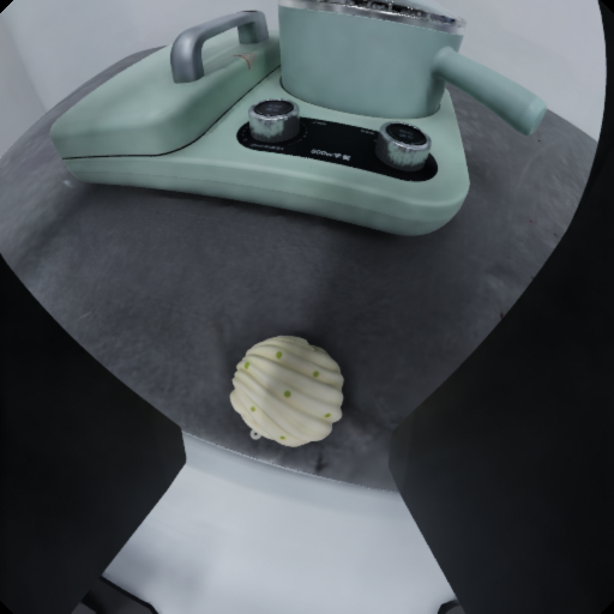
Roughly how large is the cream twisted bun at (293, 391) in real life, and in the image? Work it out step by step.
True size: about 5.3 cm
Opposite edges: (232, 379), (342, 401)
Apparent size = sqrt((342 - 232)^2 + (401 - 379)^2) = 112 px
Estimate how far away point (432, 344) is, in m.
0.17
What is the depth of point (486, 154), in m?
0.27
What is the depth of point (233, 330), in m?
0.17
